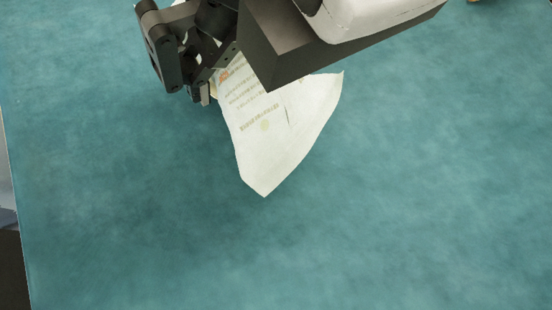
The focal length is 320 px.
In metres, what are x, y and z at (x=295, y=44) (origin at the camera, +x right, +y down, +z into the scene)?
(0.006, -0.035, 0.104)

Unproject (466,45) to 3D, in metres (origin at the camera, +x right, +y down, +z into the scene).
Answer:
(0.246, -0.142, 0.420)

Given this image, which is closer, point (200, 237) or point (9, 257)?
point (200, 237)

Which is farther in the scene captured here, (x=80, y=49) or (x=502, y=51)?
(x=502, y=51)

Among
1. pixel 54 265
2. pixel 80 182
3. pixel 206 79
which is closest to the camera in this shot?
pixel 206 79

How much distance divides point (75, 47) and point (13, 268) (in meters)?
0.338

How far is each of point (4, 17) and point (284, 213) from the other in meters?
0.361

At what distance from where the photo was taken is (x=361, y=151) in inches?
14.02

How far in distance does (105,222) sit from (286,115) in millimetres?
198

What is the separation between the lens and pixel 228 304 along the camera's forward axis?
0.294m

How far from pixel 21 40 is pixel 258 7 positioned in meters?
0.358

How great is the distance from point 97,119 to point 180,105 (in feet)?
0.268

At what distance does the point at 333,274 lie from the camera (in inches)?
12.36

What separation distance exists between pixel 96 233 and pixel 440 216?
0.342 metres

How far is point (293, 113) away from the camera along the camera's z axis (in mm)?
244

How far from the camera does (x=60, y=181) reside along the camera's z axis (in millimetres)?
305

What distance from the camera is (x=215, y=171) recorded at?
0.327 m

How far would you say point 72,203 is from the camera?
0.301m

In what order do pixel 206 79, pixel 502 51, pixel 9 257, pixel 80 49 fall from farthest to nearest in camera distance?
1. pixel 9 257
2. pixel 502 51
3. pixel 80 49
4. pixel 206 79

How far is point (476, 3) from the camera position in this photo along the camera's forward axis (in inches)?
17.48

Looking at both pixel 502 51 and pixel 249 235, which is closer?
pixel 249 235

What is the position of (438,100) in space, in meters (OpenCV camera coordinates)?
(0.195, -0.065, 0.389)

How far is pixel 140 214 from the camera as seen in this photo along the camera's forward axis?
306 millimetres
